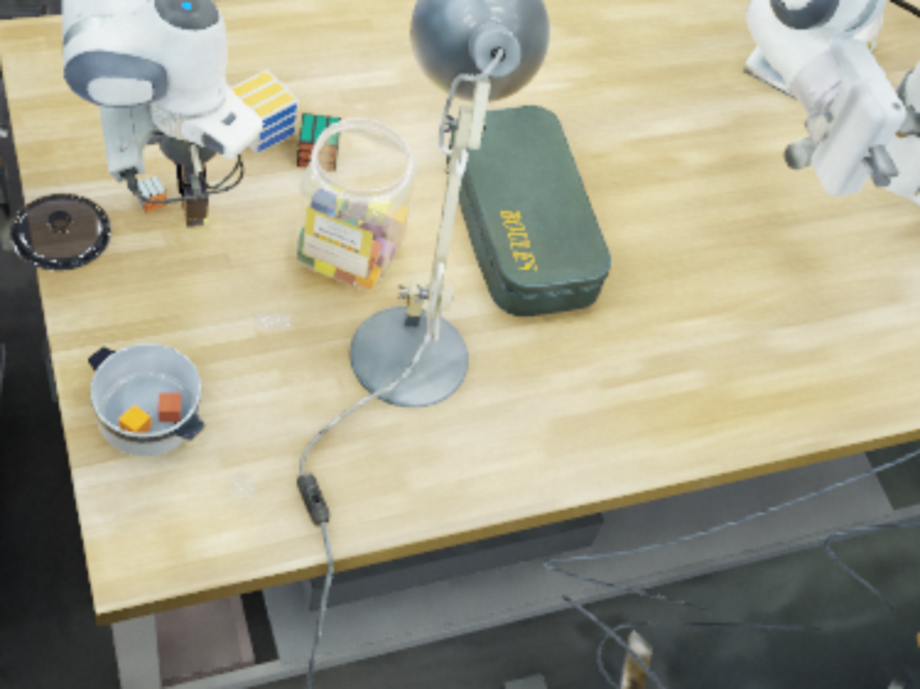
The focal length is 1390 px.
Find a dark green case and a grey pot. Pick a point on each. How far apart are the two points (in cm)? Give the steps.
Dark green case: pixel (531, 165), depth ≈ 189.8 cm
Grey pot: pixel (116, 386), depth ≈ 167.2 cm
Offset in the image plane ≈ 57.5 cm
Depth offset = 189.8 - 167.2 = 22.6 cm
Total distance = sqrt(offset in the image plane^2 + depth offset^2) = sqrt(57.5^2 + 22.6^2) = 61.8 cm
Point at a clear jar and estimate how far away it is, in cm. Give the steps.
Pixel: (366, 199)
Edge pixels: (340, 278), (369, 120)
Span in pixels = sqrt((369 - 340)^2 + (278 - 120)^2) = 161 px
True span ≈ 21.0 cm
Distance = focal length * true span / span in pixels = 1390 * 21.0 / 161 = 181.3 cm
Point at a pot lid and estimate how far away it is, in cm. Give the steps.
Pixel: (47, 221)
Edge pixels: (10, 232), (112, 232)
Span in pixels = 112 - 10 = 102 px
True span ≈ 12.4 cm
Distance = focal length * true span / span in pixels = 1390 * 12.4 / 102 = 169.0 cm
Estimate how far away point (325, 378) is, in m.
1.734
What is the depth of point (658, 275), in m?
1.924
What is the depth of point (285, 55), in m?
2.031
